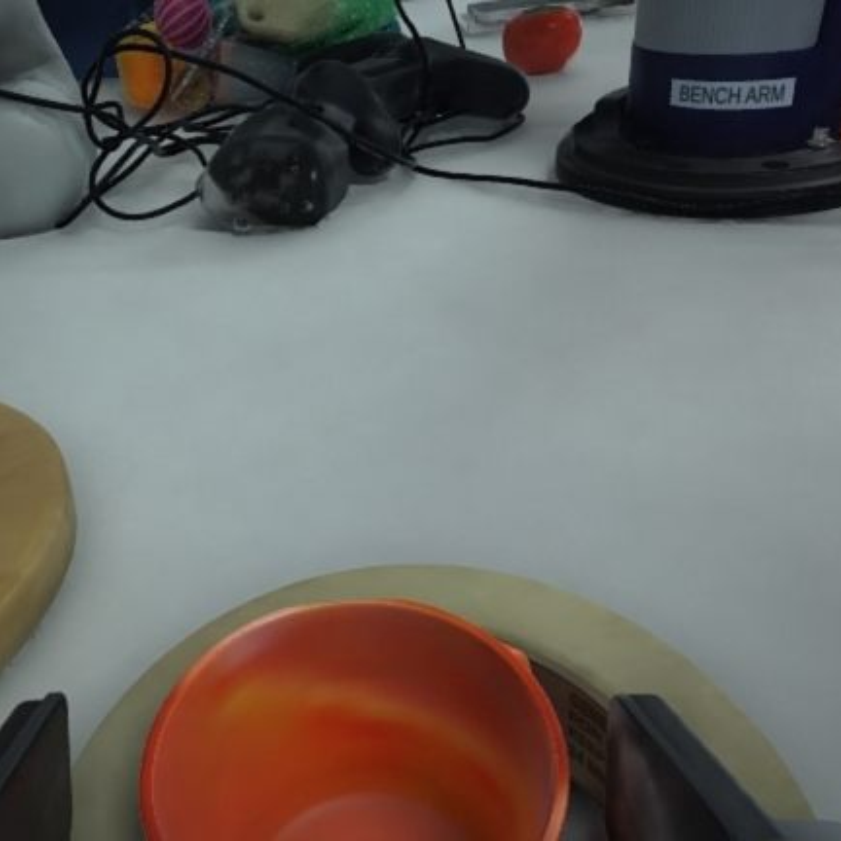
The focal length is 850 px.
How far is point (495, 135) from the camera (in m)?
0.51
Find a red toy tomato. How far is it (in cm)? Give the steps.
Position in the image: (536, 53)
Edges: (502, 40), (580, 40)
Size in the image = 580 - 502 = 78 px
True size: about 5.7 cm
Depth = focal length * true size / size in the image = 850 * 5.7 / 78 = 62.1 cm
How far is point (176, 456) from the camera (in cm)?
26.6
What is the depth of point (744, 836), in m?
0.09
